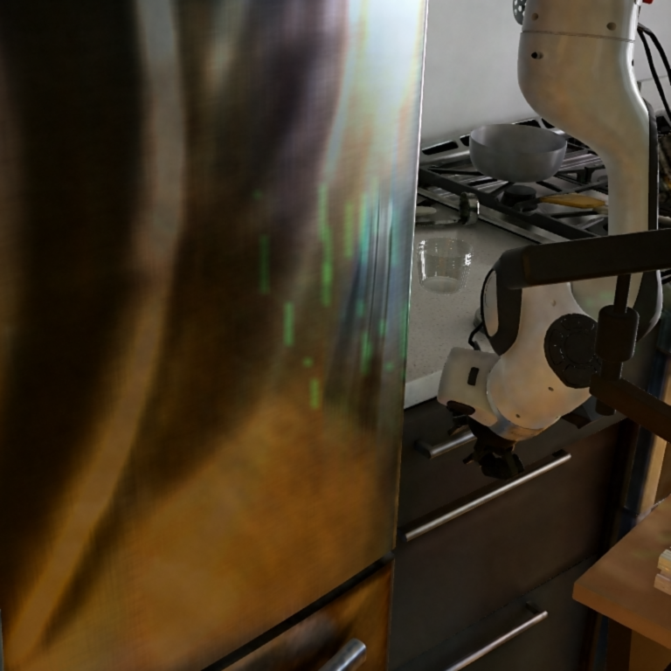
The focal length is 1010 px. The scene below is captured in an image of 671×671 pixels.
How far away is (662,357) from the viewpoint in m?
1.561

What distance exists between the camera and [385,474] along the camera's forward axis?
0.948 m

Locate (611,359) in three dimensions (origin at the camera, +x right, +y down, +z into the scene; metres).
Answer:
(0.211, 0.018, 0.771)

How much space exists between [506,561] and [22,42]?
123.9 centimetres

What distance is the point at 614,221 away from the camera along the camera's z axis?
105.1 centimetres

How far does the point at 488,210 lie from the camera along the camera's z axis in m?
1.909

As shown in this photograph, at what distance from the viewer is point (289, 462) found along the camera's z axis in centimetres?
83.9

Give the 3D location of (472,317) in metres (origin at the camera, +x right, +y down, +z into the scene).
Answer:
(0.192, -0.025, 1.419)

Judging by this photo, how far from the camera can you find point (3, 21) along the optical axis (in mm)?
550

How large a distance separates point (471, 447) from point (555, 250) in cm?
66.6

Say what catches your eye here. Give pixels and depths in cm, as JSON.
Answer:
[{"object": "grey bowl", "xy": [529, 145], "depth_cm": 193.5}, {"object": "steel scoop", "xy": [466, 212], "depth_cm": 177.2}, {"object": "small clear glass container", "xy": [443, 275], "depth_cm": 146.2}]

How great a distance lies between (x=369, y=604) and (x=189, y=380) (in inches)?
15.24

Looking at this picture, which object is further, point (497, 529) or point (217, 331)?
point (497, 529)

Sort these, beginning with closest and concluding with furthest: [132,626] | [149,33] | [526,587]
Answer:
[149,33] < [132,626] < [526,587]

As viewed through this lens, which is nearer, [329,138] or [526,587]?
[329,138]

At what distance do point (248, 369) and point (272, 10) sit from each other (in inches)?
10.31

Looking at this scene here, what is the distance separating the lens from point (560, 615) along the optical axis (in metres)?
1.773

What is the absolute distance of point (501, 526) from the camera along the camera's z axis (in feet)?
5.080
